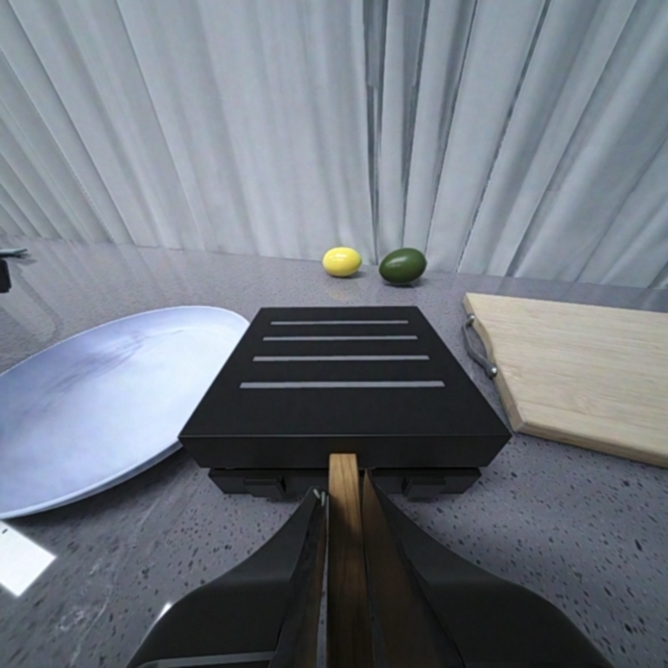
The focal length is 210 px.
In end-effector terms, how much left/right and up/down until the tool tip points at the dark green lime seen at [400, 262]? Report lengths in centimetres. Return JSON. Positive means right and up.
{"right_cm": 11.1, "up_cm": 23.8}

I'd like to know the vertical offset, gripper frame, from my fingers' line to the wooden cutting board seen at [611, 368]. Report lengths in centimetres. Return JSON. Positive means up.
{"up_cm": 5.8}

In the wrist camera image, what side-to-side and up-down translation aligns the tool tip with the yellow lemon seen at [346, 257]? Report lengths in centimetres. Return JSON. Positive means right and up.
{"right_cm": 2.0, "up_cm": 26.8}

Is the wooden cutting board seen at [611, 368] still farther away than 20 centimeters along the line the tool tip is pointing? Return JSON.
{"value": false}

